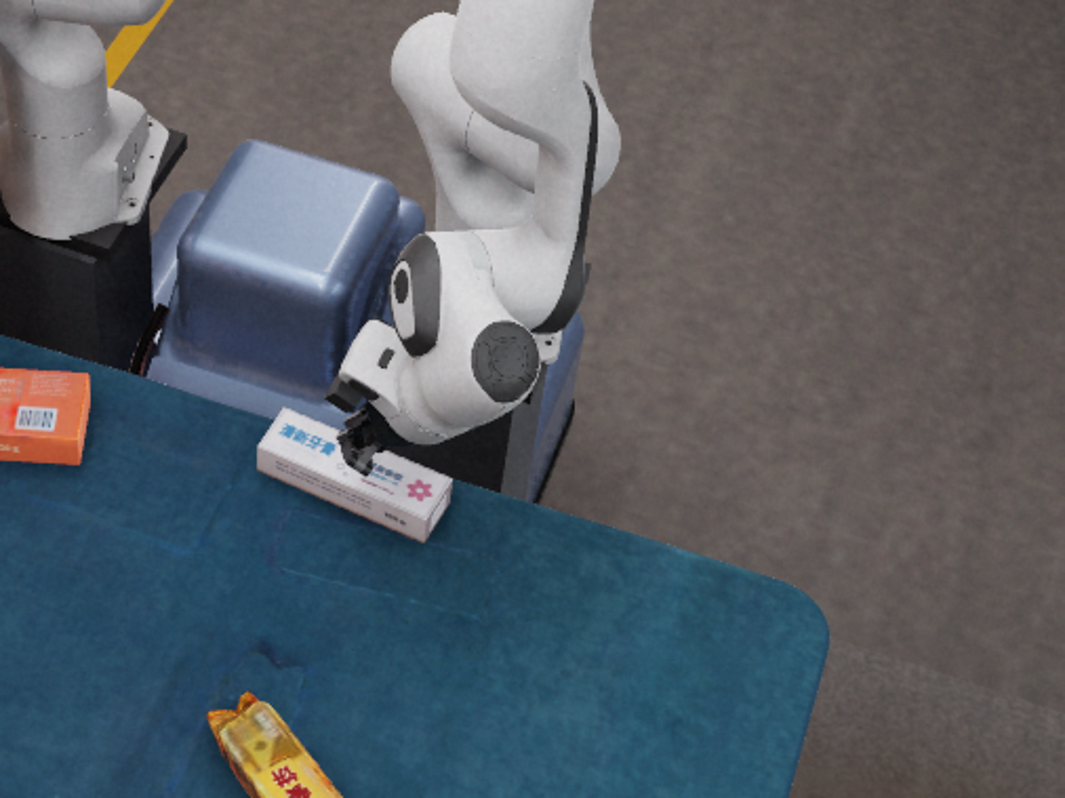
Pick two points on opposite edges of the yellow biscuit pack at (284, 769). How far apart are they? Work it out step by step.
Physical span ≈ 6.5 cm
Edge pixels: (250, 796), (307, 752)
Span in the image = sqrt((307 - 250)^2 + (796 - 752)^2) = 72 px
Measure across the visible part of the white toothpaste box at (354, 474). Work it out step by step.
Physical span ≈ 20.0 cm
Edge pixels: (265, 435), (443, 513)
Span in the image = sqrt((443 - 265)^2 + (513 - 435)^2) = 194 px
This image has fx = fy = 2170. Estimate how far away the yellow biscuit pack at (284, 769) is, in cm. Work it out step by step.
Distance from the camera = focal length * physical span / span in the image = 2170 * 6.5 / 72 = 195.9 cm
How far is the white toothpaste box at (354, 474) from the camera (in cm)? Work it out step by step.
Distance from the camera = focal length * physical span / span in the image = 2170 * 20.0 / 194 = 223.7 cm
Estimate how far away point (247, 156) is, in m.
2.507
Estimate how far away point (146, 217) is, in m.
2.545
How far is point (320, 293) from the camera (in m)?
2.388
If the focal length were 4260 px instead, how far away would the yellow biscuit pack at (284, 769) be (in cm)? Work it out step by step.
Distance from the camera = focal length * physical span / span in the image = 4260 * 6.5 / 72 = 384.6 cm
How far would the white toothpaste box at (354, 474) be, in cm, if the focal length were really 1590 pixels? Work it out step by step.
Distance from the camera = focal length * physical span / span in the image = 1590 * 20.0 / 194 = 163.9 cm
